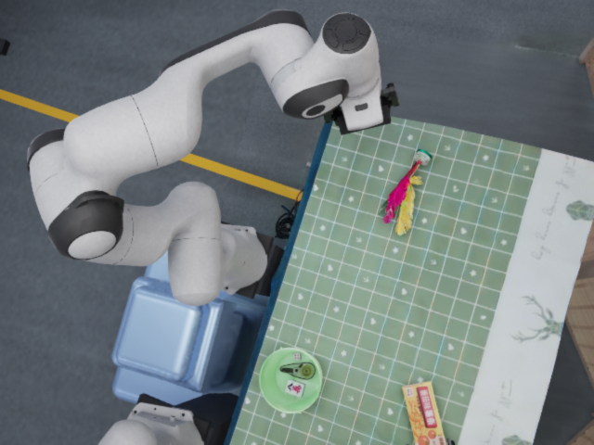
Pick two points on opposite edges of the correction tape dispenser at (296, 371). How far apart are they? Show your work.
Physical size ≈ 8.9 cm
Opposite edges: (280, 371), (315, 371)
Apparent size = 315 - 280 = 35 px
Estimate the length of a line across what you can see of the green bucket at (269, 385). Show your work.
Physical size ≈ 14.9 cm
Opposite edges: (288, 413), (292, 347)
Apparent size = √((292 - 288)² + (413 - 347)²) = 66 px
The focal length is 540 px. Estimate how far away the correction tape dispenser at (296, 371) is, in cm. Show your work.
Distance = focal length × physical size / apparent size = 540 × 8.9 / 35 = 137.3 cm
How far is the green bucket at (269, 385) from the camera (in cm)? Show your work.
Distance = focal length × physical size / apparent size = 540 × 14.9 / 66 = 121.9 cm
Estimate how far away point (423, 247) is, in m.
1.364
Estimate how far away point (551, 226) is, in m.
1.314
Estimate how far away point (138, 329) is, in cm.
143.8
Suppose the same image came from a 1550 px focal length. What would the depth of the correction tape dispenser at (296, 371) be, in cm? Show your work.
Distance = focal length × physical size / apparent size = 1550 × 8.9 / 35 = 394.1 cm
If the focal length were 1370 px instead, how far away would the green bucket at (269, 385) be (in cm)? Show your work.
Distance = focal length × physical size / apparent size = 1370 × 14.9 / 66 = 309.3 cm
